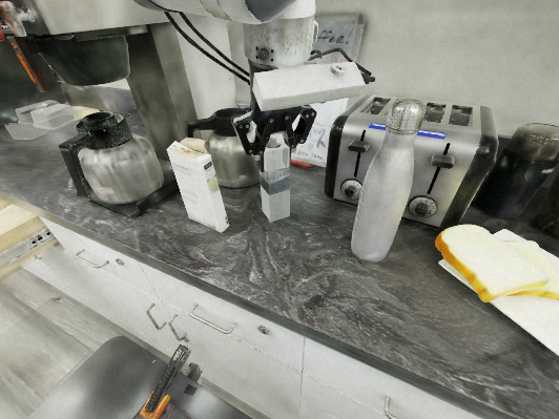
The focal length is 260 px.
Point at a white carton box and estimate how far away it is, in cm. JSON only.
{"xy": [197, 175], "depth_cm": 46.4}
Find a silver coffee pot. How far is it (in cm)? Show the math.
Position in the image: (104, 159)
Edges: (71, 176), (150, 143)
Size in the image = sqrt((150 - 71)^2 + (176 - 143)^2) = 86 px
True size ≈ 17.8 cm
Depth = focal length * true size / size in the image = 260 * 17.8 / 86 = 53.8 cm
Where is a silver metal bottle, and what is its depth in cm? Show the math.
Position in the image: (376, 211)
Edges: (361, 187), (407, 198)
Size in the image = sqrt((407 - 361)^2 + (198 - 187)^2) = 47 px
True size ≈ 6.8 cm
Depth = focal length * true size / size in the image = 260 * 6.8 / 47 = 37.6 cm
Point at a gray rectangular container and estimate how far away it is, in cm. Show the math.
Position in the image: (277, 201)
Edges: (274, 137), (274, 220)
Size in the image = 220 - 137 = 83 px
True size ≈ 16.3 cm
Depth = focal length * true size / size in the image = 260 * 16.3 / 83 = 51.1 cm
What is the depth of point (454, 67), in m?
0.59
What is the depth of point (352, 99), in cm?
72.7
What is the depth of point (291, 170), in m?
0.74
